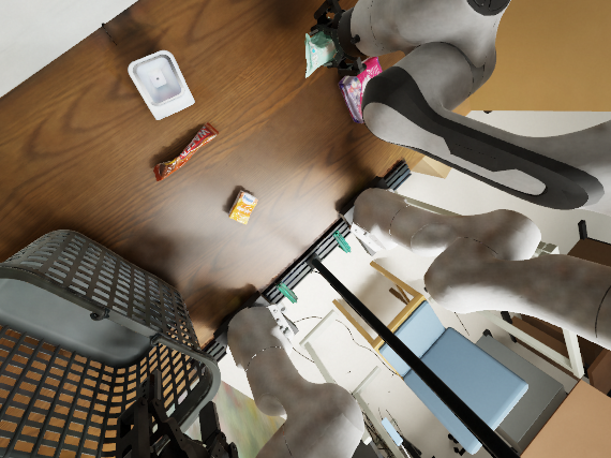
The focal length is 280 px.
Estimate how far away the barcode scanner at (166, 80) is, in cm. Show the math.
Real size ≈ 8.9 cm
Opposite edges: (140, 94), (182, 73)
Apparent size = √((182 - 140)² + (94 - 73)²) = 47 px
Distance from the camera = focal length · real size / apparent size = 280 · 8.9 / 47 = 53.0 cm
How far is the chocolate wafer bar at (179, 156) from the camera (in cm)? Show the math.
Real size ≈ 17.2 cm
Opposite edges: (155, 177), (214, 128)
Apparent size = √((214 - 155)² + (177 - 128)²) = 77 px
Distance from the camera = focal length · real size / apparent size = 280 · 17.2 / 77 = 62.5 cm
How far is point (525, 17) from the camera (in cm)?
69.7
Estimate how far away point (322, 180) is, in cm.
82.1
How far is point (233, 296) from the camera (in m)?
0.803
